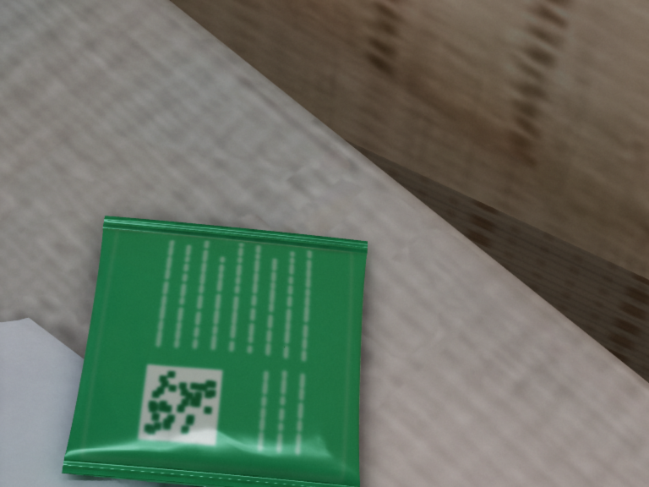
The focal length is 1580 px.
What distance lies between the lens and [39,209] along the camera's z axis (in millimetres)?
488

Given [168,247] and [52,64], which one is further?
[52,64]

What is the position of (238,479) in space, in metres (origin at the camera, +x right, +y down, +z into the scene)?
(-0.023, 0.064, 0.429)

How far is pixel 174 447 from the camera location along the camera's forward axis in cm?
42.9

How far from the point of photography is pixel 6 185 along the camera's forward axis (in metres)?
0.492

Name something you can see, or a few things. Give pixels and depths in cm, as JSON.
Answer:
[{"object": "green packet", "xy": [235, 357], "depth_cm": 44.5}]

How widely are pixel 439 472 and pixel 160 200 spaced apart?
12.5 cm

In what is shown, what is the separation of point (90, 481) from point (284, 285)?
82 millimetres

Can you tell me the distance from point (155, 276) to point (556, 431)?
12.5 cm

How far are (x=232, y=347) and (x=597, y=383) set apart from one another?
10.8cm

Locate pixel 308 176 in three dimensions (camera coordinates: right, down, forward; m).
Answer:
(-0.005, -0.021, 0.501)

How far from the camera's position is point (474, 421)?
453mm

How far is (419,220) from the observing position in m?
0.493

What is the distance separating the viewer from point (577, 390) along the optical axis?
1.513 ft

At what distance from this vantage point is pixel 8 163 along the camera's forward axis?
497 millimetres

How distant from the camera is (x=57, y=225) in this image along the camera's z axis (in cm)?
48.5

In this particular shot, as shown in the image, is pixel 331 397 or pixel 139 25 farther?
pixel 139 25

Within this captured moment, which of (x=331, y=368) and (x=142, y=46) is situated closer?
(x=331, y=368)
